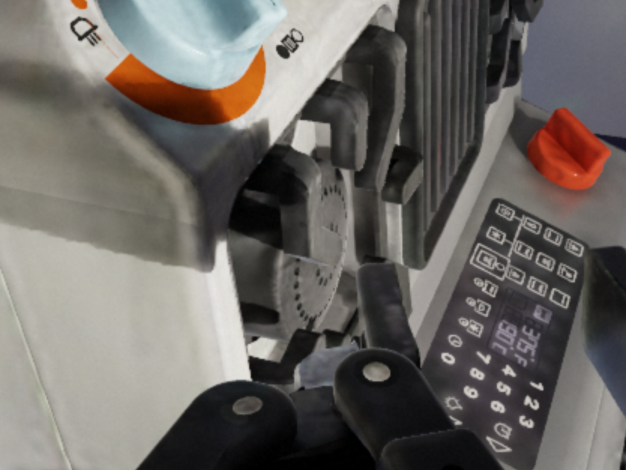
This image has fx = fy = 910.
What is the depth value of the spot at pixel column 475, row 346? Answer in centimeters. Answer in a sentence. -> Looking through the camera, the spot at pixel column 475, row 346 is about 40.8 centimeters away.
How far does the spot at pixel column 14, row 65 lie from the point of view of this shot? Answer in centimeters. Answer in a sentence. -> The spot at pixel column 14, row 65 lies at roughly 19.4 centimeters from the camera.
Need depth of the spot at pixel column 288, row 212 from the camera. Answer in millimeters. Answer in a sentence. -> Measured from the camera, the spot at pixel column 288, row 212 is 228 millimeters away.
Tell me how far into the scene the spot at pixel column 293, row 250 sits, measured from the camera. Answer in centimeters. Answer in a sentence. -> The spot at pixel column 293, row 250 appears at a camera distance of 23.5 centimeters.
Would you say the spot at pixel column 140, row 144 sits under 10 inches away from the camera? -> yes
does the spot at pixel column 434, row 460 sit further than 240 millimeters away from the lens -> no
